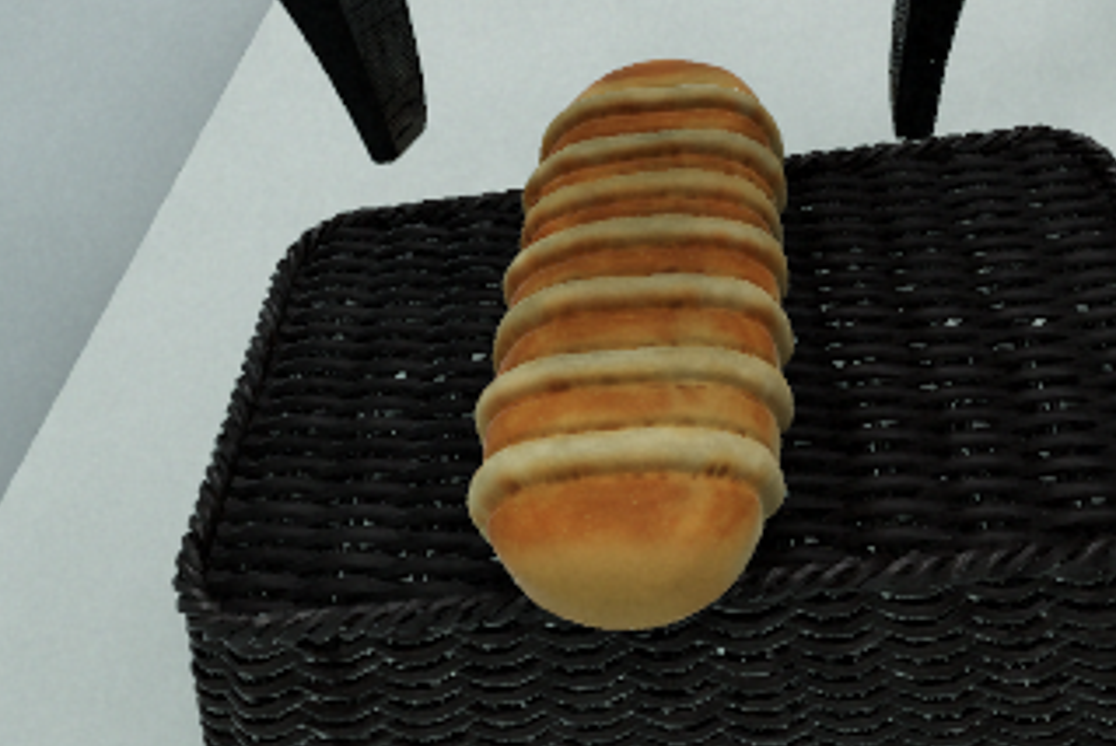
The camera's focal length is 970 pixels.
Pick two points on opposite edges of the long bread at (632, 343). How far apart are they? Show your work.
Actual size ≈ 6.3 cm
Endpoints: (497, 332), (790, 356)
Apparent size = sqrt((790 - 497)^2 + (356 - 332)^2) = 294 px
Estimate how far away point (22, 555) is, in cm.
33.8
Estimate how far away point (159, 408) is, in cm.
37.4
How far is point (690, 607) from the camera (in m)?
0.18
